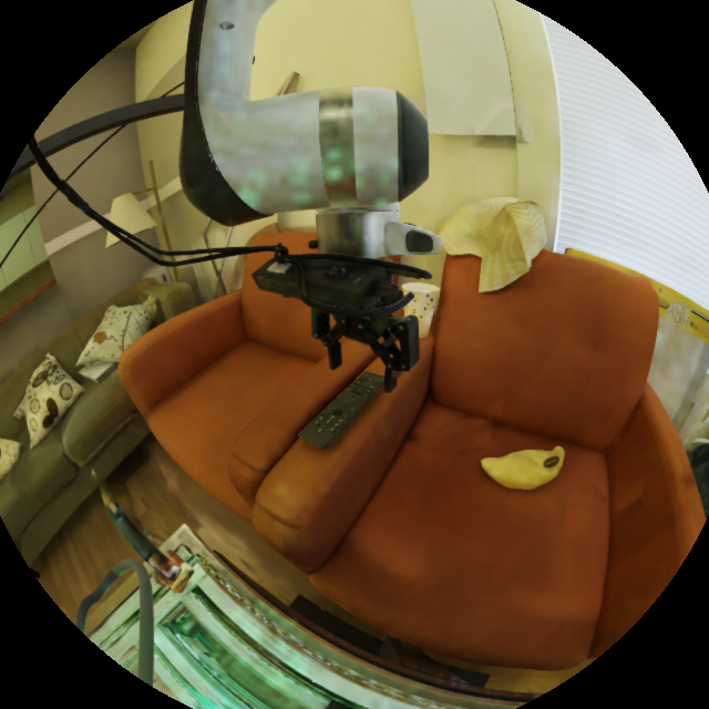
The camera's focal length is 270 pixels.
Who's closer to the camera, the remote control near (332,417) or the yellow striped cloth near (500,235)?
I'd say the remote control.
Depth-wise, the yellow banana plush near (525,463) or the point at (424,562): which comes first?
The point at (424,562) is closer to the camera.
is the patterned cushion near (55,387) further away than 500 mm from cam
Yes.
